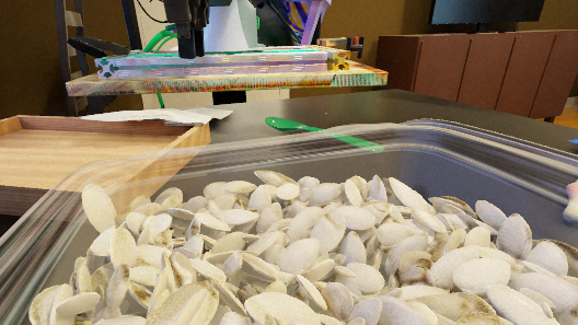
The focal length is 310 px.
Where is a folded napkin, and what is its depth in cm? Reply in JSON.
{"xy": [160, 114], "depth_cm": 34.6}
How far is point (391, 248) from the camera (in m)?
0.115
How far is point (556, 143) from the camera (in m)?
0.332
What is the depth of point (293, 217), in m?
0.138
